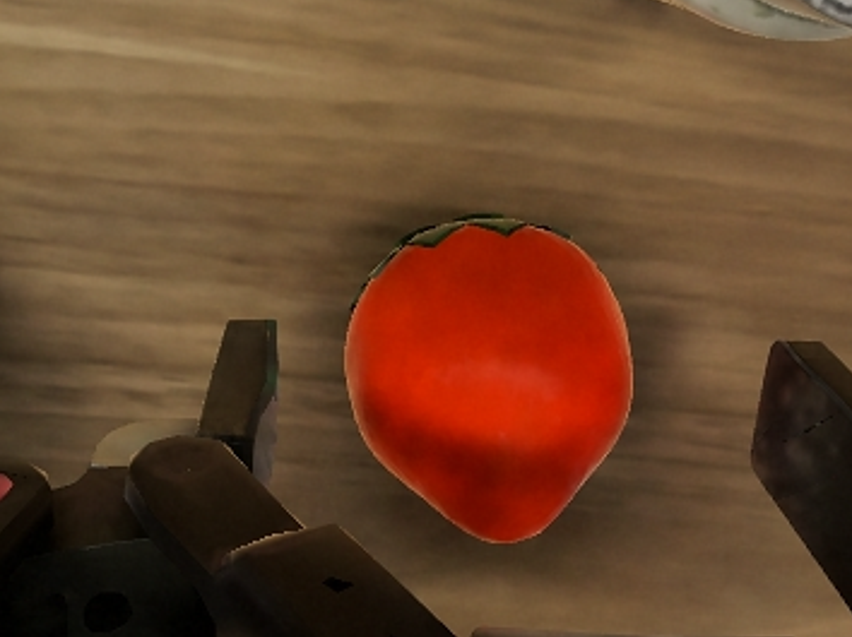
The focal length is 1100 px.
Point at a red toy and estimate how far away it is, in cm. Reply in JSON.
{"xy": [528, 395], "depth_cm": 15.0}
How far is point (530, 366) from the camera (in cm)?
15.0
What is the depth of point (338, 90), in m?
0.180
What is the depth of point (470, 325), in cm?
15.3
